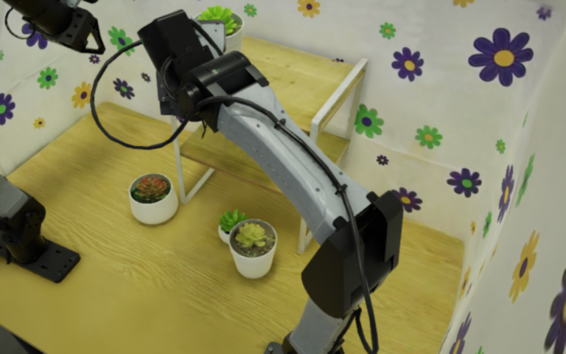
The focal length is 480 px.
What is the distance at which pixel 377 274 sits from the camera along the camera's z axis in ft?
1.697

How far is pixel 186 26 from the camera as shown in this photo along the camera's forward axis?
22.13 inches

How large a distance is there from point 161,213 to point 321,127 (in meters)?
0.428

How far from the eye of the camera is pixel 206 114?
21.10 inches

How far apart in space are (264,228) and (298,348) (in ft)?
0.977

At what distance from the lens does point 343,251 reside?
443 mm

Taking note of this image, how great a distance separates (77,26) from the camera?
0.806m

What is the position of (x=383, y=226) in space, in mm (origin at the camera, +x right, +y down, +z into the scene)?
(106, 51, 509)

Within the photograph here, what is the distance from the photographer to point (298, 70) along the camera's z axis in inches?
34.55

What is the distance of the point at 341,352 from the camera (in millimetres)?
761

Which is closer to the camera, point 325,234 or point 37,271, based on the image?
point 325,234

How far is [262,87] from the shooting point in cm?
52.4

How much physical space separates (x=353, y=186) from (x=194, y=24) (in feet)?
0.979

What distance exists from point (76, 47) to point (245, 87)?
0.439 m

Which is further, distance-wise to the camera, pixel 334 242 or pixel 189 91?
pixel 189 91

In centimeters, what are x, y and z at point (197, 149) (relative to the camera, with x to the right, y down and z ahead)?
(-17.3, -5.6, 97.8)

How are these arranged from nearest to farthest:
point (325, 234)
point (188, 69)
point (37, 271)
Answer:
point (325, 234)
point (188, 69)
point (37, 271)
